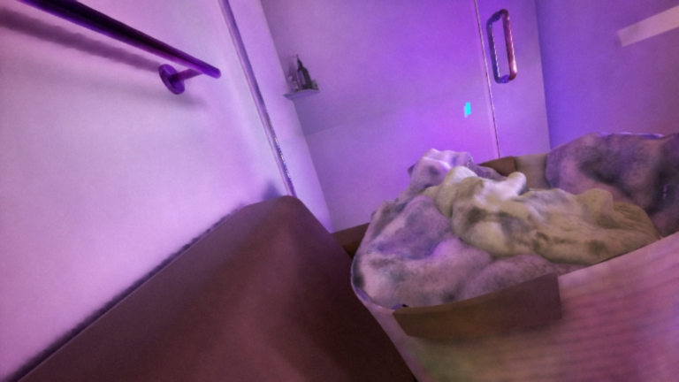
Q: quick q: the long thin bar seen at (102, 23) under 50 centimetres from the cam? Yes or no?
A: Yes
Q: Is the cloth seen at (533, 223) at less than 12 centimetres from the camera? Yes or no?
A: No
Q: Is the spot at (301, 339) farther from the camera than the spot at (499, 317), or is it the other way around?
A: The spot at (301, 339)
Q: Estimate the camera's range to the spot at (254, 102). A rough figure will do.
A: Roughly 85 centimetres
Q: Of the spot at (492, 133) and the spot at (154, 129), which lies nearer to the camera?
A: The spot at (154, 129)
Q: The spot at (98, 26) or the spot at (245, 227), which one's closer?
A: The spot at (98, 26)
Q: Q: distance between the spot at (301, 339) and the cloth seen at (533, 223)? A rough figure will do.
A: Roughly 26 centimetres
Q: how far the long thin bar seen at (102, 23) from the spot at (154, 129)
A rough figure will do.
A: Roughly 15 centimetres
